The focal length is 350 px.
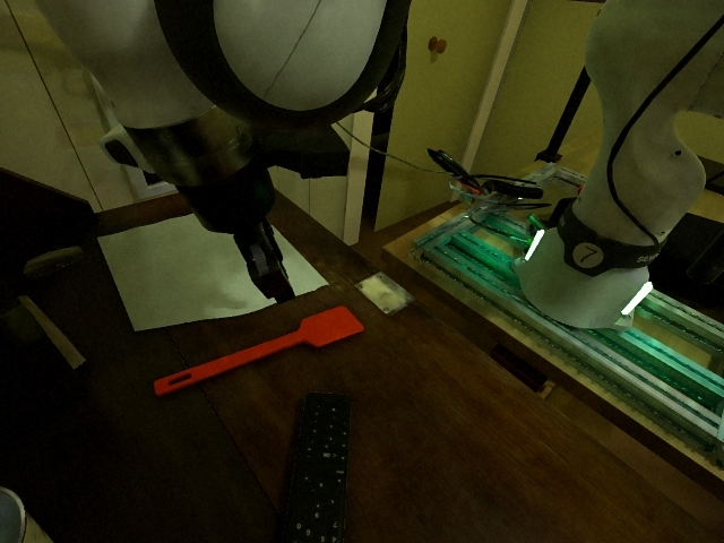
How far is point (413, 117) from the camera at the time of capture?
1.713 metres

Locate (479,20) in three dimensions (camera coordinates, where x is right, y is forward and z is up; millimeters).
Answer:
(540, 1623, 1157)

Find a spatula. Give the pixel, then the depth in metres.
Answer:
[313,332], 0.488 metres

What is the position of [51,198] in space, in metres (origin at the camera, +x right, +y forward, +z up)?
(-0.526, 0.596, 0.124)

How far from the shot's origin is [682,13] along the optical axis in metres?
0.314

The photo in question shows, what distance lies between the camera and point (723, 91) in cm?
31.7

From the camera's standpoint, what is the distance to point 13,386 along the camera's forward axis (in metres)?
0.335

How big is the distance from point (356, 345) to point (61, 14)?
41.8cm

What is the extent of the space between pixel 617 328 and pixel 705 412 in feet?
0.427

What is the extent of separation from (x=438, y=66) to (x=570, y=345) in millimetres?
1540

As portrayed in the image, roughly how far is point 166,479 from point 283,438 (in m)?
0.115

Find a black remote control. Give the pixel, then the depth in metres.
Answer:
(322, 494), 0.331 metres

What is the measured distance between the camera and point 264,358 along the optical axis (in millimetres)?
461

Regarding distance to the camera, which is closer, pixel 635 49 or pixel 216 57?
pixel 216 57

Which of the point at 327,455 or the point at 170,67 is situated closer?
the point at 170,67

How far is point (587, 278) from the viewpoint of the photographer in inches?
18.42

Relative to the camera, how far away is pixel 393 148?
5.743ft

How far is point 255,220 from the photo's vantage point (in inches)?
12.03

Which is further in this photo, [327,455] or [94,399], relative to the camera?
[94,399]
